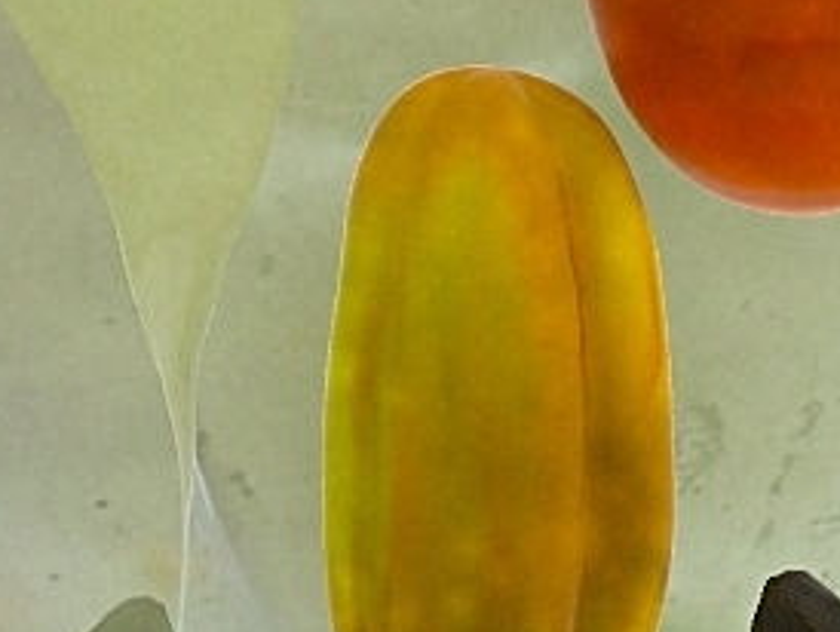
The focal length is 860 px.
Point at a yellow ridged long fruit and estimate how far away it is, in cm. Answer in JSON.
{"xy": [436, 461], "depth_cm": 10.1}
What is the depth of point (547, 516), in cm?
10.1
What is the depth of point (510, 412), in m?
0.100
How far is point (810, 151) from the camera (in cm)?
9.8
